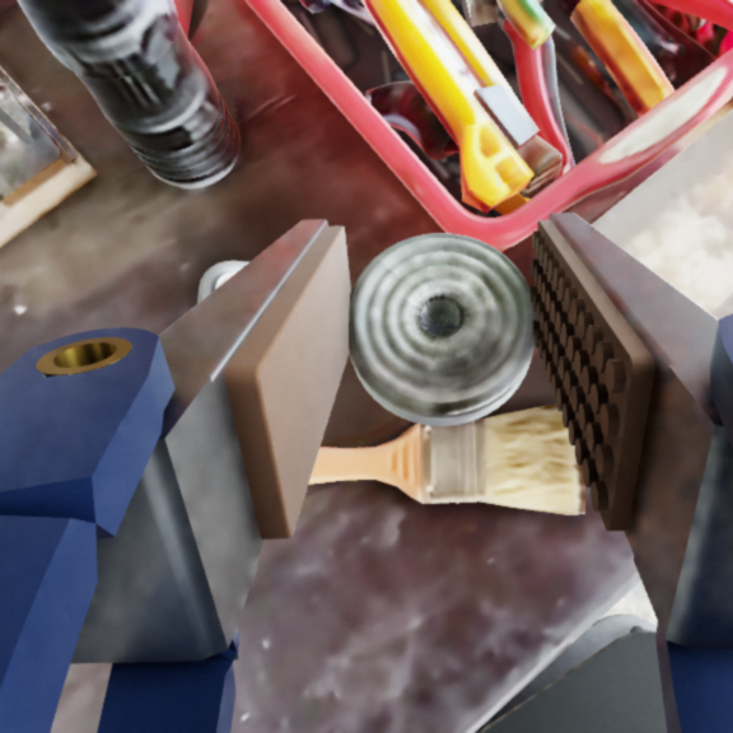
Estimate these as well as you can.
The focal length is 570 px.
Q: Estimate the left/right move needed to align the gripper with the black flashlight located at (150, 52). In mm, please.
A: Just about 115 millimeters left.
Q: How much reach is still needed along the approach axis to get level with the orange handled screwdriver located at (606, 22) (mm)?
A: The orange handled screwdriver located at (606, 22): 227 millimeters.
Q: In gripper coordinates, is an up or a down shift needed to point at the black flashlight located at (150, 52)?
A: Move up.
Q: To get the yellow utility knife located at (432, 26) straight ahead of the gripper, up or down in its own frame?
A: Go up.
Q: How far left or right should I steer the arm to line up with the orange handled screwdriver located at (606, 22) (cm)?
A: 8.2 centimeters right, roughly.
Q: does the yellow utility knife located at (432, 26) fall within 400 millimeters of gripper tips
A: yep
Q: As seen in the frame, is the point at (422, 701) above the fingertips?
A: Nope.
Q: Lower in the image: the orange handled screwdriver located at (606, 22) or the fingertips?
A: The fingertips are lower in the image.
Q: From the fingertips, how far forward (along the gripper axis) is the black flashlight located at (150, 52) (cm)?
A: 16.6 centimeters more.
